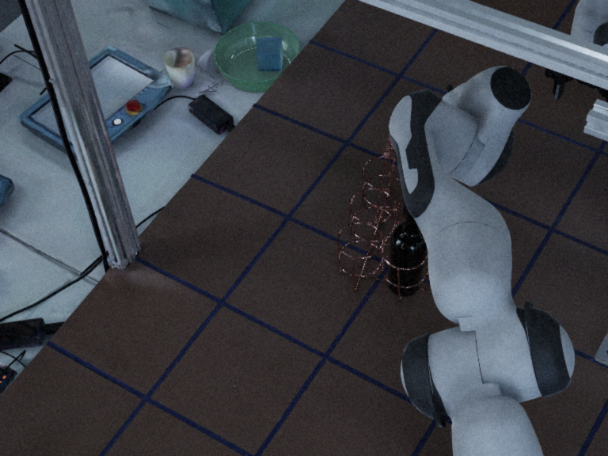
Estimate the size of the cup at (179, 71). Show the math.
True size ≈ 9.6 cm
Endpoints: (179, 47), (179, 88)
Size in the image = 88 - 47 = 41 px
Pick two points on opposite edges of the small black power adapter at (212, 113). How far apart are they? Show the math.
True size ≈ 5.4 cm
Endpoints: (205, 124), (219, 106)
Size in the image = √((219 - 205)² + (124 - 106)²) = 23 px
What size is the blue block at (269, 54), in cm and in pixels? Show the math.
True size ≈ 8.0 cm
Endpoints: (269, 37), (269, 71)
Size in the image = 71 - 37 = 34 px
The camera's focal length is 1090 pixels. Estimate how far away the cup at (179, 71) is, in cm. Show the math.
Distance from the camera = focal length × true size / size in the image = 1090 × 9.6 / 41 = 255.2 cm
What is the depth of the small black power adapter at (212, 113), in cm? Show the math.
Distance from the camera = focal length × true size / size in the image = 1090 × 5.4 / 23 = 255.9 cm
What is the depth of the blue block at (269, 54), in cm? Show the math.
Distance from the camera = focal length × true size / size in the image = 1090 × 8.0 / 34 = 256.5 cm
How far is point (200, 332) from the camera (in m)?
2.097
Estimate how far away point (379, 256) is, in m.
2.185
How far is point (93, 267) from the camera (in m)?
2.233
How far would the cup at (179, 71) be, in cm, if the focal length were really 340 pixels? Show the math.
Distance from the camera = focal length × true size / size in the image = 340 × 9.6 / 41 = 79.6 cm
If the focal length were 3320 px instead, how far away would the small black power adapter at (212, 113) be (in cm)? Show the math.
Distance from the camera = focal length × true size / size in the image = 3320 × 5.4 / 23 = 779.5 cm
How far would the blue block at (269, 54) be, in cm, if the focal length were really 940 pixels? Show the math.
Distance from the camera = focal length × true size / size in the image = 940 × 8.0 / 34 = 221.2 cm
